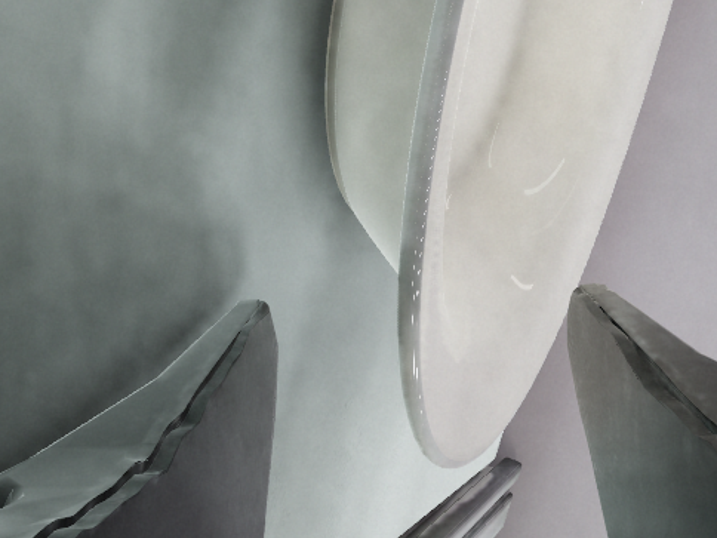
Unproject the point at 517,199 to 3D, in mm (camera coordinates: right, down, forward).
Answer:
(42, -19, 238)

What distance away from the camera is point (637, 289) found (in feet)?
1.611

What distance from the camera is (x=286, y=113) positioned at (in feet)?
0.513

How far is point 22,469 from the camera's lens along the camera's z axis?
0.087 m

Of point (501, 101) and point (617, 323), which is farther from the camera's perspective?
point (501, 101)

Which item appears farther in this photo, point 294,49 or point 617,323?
point 294,49

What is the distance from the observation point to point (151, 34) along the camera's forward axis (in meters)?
0.119

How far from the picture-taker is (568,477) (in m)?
0.510

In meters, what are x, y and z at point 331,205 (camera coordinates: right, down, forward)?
(-0.006, -0.013, 0.184)

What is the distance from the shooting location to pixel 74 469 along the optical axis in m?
0.086

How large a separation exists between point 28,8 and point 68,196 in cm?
2.4

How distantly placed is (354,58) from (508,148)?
9.9cm

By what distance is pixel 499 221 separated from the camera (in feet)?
0.762

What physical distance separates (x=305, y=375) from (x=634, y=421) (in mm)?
100

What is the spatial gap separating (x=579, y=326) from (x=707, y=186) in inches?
14.72

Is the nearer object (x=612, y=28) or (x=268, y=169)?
(x=268, y=169)

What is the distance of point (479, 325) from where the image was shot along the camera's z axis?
200 millimetres
